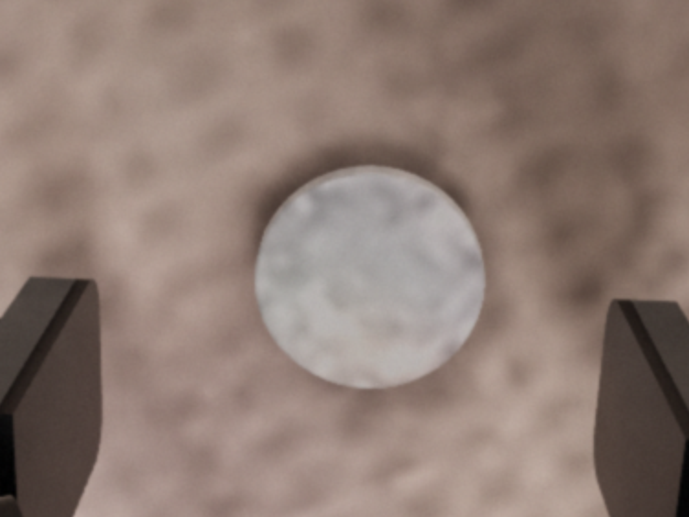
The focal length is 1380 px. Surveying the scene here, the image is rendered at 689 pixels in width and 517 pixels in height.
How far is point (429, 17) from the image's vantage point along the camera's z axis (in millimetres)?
162

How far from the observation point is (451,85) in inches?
6.50

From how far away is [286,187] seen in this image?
0.170m

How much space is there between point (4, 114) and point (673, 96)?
0.264ft

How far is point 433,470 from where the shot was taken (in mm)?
182

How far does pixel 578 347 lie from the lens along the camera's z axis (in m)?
0.176

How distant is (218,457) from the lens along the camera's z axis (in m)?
0.183

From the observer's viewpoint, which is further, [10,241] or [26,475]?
[10,241]

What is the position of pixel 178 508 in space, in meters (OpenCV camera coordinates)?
(-0.022, 0.034, 0.185)

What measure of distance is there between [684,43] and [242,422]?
2.89 inches

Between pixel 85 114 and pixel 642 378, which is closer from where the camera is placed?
pixel 642 378

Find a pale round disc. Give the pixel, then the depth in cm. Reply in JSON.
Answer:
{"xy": [387, 307], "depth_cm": 16.7}

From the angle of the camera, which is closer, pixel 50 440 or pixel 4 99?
pixel 50 440

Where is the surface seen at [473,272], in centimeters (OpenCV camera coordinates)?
(1.6, 0.2, 16.6)

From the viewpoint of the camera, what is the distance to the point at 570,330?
175mm

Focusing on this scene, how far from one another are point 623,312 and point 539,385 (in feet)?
0.112

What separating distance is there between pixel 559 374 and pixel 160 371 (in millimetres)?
51

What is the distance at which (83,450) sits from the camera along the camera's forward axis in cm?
14.9
